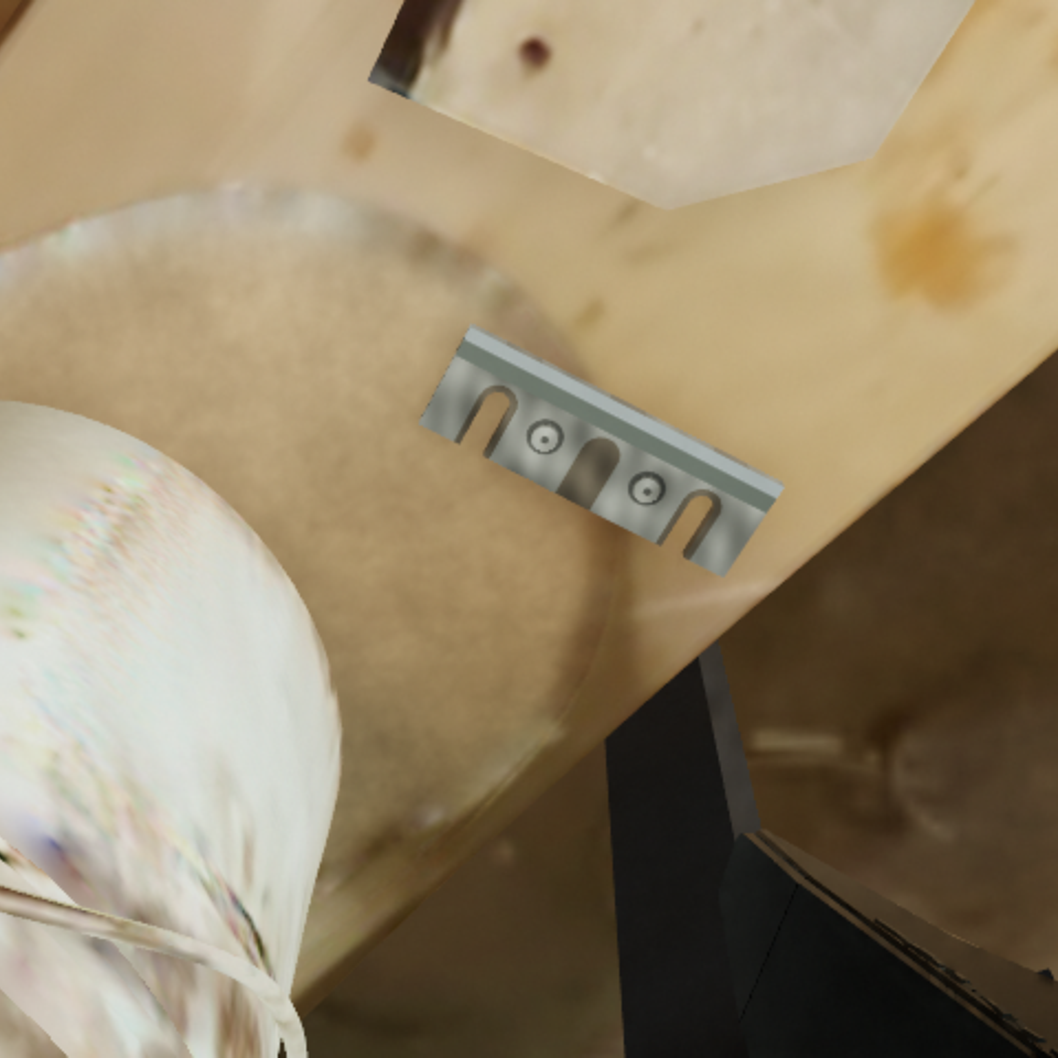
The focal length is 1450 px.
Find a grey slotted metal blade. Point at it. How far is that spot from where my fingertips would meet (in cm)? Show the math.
Where the fingertips would meet: pixel (305, 807), depth ≈ 14.5 cm
Grey slotted metal blade: pixel (571, 433), depth ≈ 34.9 cm
Forward = object depth − fingertip depth = 34.9 − 14.5 = 20.4 cm
Right of the fingertips ≈ 5.7 cm
Down from the fingertips ≈ -5.1 cm
Distance = √(forward² + right² + down²) = √(20.4² + 5.7² + (-5.1)²) = 21.8 cm
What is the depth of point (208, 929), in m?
0.260
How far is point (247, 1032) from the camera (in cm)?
26.6
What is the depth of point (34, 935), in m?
0.217
